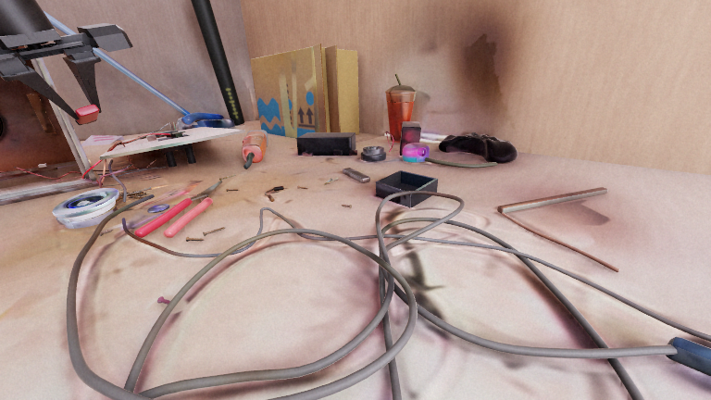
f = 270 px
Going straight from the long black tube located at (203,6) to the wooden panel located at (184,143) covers 0.923m.
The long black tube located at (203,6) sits 1.082m from the camera.
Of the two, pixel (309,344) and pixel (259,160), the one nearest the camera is pixel (309,344).
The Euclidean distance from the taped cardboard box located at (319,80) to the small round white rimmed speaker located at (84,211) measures 0.630m.
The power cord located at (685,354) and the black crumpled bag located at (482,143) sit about 0.560m from each other.
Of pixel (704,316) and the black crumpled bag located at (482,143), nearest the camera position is pixel (704,316).
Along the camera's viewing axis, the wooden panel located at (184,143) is 0.522m out.
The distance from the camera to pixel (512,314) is 0.214m.
